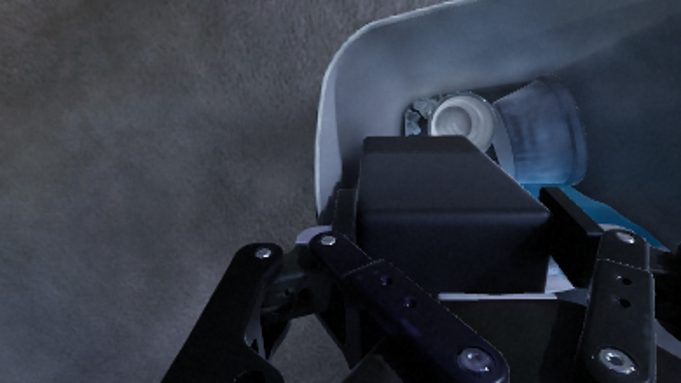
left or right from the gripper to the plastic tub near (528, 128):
Right
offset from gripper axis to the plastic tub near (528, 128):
4.9 in to the right, then 1.2 in down
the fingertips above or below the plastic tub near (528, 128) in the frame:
Below
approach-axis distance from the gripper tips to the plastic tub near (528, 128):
8.6 in
